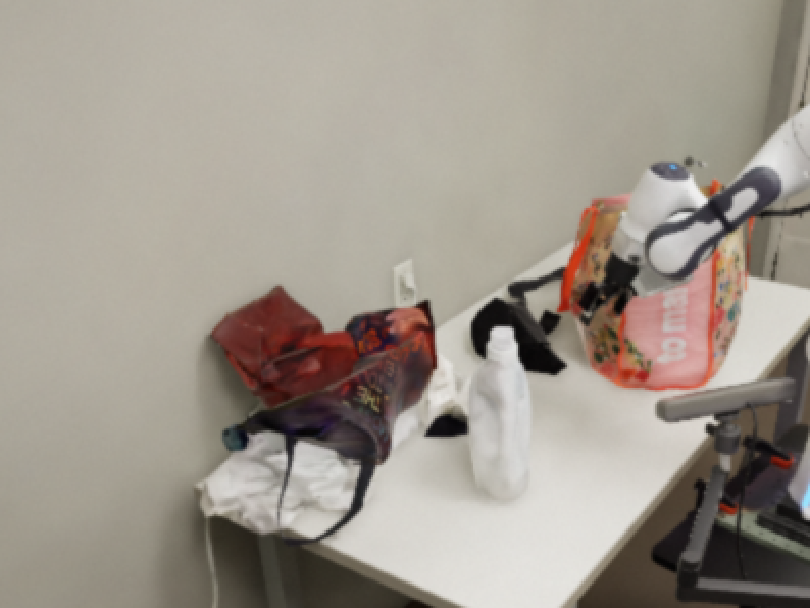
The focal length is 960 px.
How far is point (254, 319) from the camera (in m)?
1.810
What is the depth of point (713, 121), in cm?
353.5
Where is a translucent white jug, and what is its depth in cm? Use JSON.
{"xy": [494, 394], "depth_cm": 168.3}
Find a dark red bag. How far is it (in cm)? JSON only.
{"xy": [372, 415], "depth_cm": 170.1}
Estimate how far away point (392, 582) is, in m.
1.627
